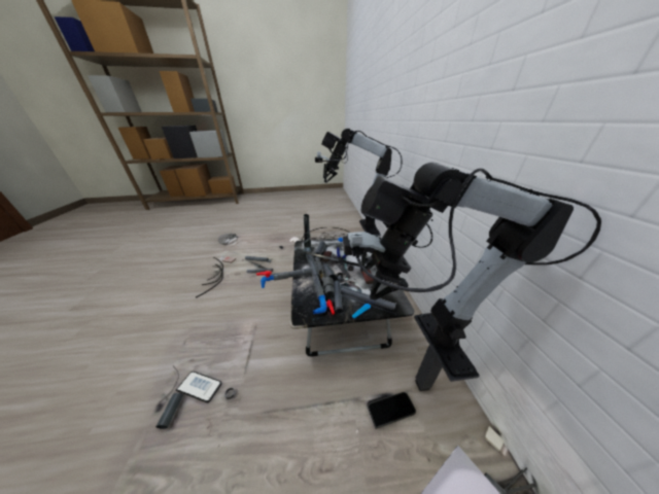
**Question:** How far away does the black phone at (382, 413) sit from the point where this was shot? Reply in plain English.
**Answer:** Close to 69.9 centimetres.

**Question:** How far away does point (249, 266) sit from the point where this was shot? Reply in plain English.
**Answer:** Close to 143.2 centimetres.

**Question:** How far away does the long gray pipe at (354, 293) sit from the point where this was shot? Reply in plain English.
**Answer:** Close to 80.1 centimetres.

